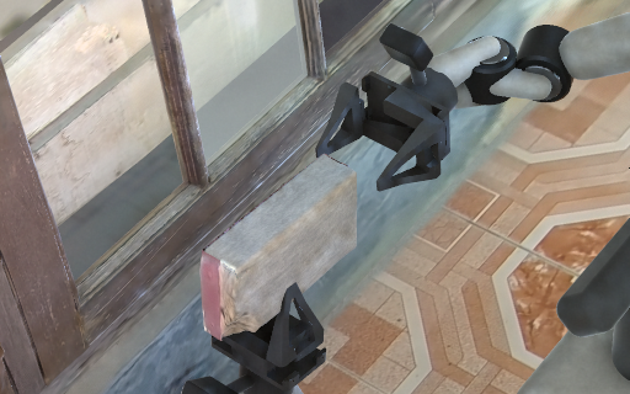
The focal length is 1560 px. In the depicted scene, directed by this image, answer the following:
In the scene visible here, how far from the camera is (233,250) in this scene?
1429mm

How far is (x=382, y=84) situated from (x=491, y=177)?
0.649m

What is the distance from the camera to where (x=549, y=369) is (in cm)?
120.2

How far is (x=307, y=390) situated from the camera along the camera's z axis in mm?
1974

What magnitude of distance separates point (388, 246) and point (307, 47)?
0.385 metres

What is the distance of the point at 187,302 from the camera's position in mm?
1787

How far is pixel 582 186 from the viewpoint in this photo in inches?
85.68

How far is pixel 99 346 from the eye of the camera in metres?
1.726

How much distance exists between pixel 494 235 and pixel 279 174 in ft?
1.258

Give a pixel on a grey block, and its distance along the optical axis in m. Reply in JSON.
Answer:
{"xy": [249, 277], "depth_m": 1.428}

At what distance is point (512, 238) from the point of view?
2122 millimetres

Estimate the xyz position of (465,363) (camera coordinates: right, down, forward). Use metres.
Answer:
(0.191, 0.211, 1.982)

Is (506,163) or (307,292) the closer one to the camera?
(307,292)

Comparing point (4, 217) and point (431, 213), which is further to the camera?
point (431, 213)

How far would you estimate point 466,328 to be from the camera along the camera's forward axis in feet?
6.632

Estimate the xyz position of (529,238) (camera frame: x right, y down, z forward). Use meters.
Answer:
(0.291, 0.056, 2.119)

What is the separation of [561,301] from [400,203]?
1023 mm

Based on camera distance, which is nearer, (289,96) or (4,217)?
(4,217)
